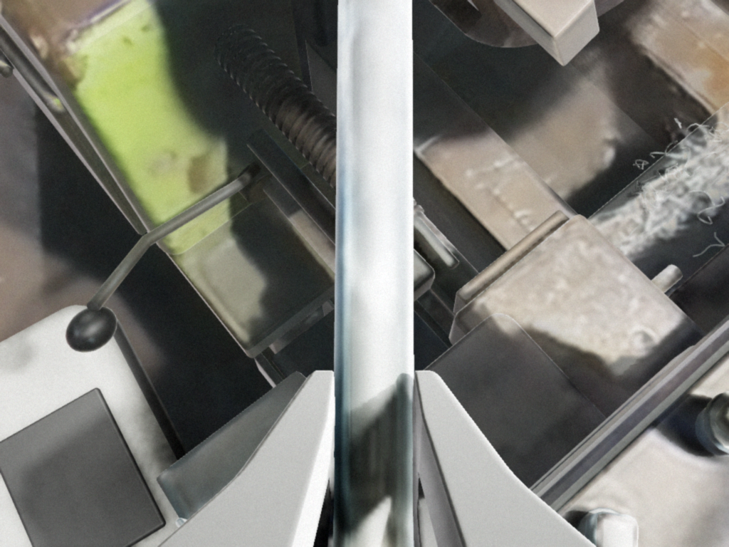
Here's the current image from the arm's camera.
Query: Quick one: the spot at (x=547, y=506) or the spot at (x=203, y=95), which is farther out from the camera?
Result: the spot at (x=203, y=95)
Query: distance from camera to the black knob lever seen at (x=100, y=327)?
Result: 602 millimeters
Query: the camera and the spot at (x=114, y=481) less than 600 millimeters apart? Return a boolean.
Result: false
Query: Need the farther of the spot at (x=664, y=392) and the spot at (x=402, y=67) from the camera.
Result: the spot at (x=664, y=392)
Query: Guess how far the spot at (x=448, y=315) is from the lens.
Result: 1014 millimeters
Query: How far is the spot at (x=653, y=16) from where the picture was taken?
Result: 700 millimeters
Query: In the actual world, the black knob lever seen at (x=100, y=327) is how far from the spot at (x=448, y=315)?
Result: 514 millimeters
